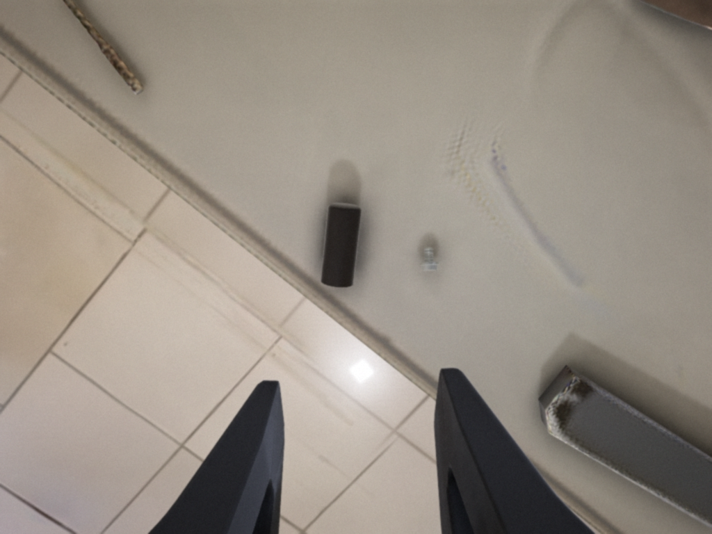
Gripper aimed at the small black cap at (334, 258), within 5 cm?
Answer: Yes.
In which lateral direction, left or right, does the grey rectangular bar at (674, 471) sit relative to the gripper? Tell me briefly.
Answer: From what I can see, right.
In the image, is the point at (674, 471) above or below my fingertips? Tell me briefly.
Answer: The point at (674, 471) appears below the fingertips in the image.
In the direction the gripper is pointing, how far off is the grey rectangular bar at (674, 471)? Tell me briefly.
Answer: I'd say 4.4 cm.
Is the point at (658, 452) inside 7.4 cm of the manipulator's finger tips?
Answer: No.
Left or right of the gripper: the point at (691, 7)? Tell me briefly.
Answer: From what I can see, right.
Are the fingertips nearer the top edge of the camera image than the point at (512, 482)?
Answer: Yes.
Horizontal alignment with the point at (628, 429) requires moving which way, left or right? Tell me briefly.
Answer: That's right.
